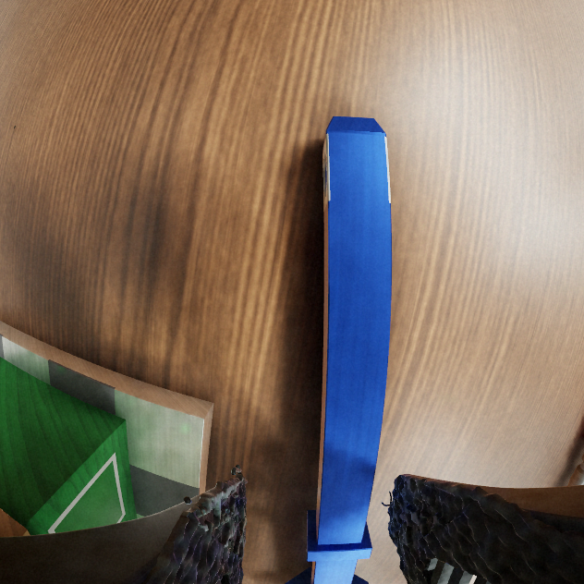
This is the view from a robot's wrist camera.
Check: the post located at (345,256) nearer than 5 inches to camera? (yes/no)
Yes.
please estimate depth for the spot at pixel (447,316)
8.1 centimetres.
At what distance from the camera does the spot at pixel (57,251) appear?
8.3 centimetres.
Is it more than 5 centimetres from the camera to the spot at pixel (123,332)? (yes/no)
Yes.
